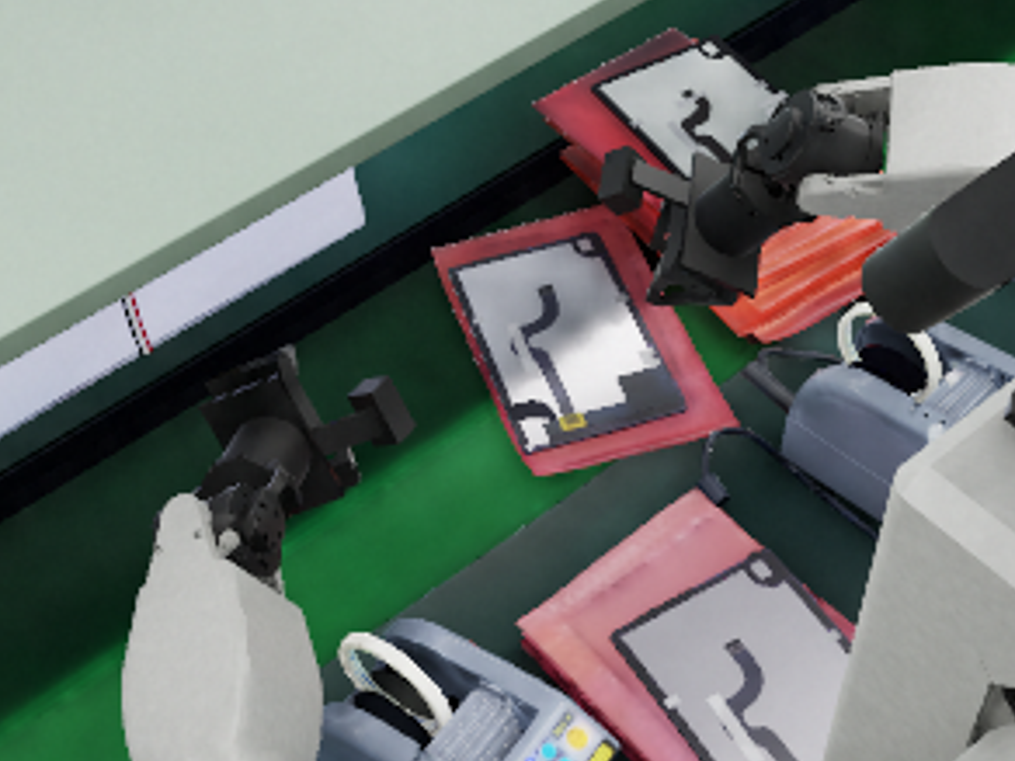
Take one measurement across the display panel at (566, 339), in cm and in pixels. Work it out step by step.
Physical size ≈ 15.2 cm
Opposite edges: (490, 371), (638, 310)
Size in the image = √((638 - 490)² + (371 - 310)²) = 160 px
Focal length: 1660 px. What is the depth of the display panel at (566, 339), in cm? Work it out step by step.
Distance from the camera = focal length × physical size / size in the image = 1660 × 15.2 / 160 = 157.7 cm
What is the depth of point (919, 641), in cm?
60.0
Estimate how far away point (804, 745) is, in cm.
119.7
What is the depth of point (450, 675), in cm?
117.7
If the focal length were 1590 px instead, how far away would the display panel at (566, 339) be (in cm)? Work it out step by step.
Distance from the camera = focal length × physical size / size in the image = 1590 × 15.2 / 160 = 151.1 cm
